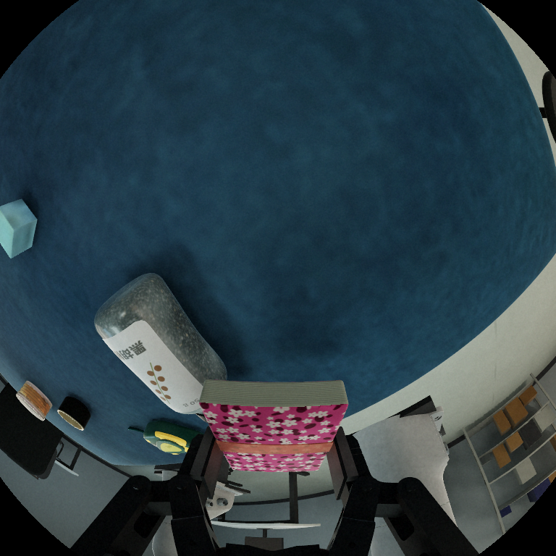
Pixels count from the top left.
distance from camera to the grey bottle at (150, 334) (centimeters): 11.8
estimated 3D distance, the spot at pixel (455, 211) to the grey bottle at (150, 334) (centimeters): 21.7
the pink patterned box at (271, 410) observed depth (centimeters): 8.0
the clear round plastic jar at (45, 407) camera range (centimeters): 27.8
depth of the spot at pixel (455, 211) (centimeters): 13.2
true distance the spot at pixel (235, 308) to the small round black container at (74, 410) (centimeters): 36.8
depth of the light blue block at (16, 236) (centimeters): 10.9
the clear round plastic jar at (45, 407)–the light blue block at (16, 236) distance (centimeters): 46.1
